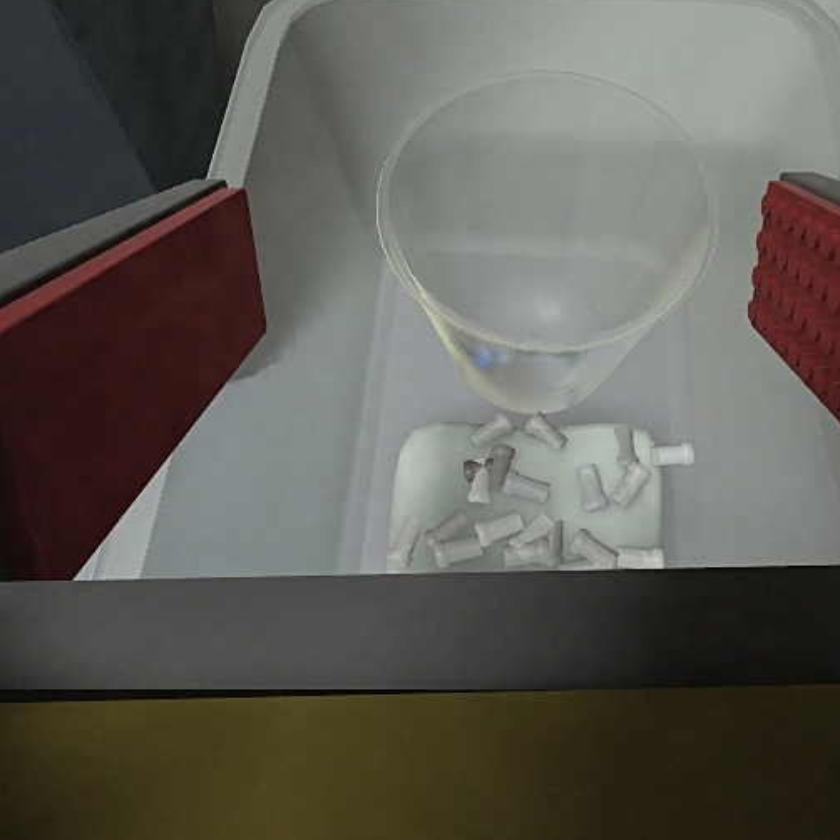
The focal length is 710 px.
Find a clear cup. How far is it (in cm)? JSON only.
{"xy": [621, 199], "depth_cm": 16.9}
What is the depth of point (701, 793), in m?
0.017
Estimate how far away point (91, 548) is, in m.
0.060
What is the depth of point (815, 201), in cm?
8.5
